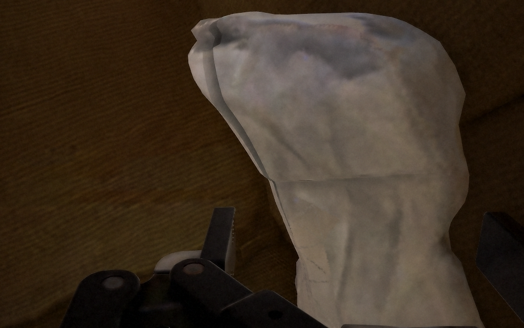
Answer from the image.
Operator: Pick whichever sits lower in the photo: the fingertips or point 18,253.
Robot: Point 18,253.
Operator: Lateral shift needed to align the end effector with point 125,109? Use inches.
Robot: 5.0 inches to the left.
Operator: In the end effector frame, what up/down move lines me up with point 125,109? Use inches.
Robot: 0.4 inches up.
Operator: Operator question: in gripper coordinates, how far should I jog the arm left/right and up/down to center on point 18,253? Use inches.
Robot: 7.3 inches to the left and 2.7 inches down.
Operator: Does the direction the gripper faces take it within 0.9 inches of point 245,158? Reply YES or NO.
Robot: NO.
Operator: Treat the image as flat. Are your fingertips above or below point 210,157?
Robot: Below.
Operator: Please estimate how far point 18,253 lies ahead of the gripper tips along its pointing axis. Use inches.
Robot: 3.5 inches.
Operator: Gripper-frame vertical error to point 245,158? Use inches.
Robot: 1.1 inches down.
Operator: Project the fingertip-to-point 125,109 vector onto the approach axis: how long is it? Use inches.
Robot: 5.7 inches.
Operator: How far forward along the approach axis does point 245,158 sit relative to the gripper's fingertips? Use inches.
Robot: 6.3 inches.
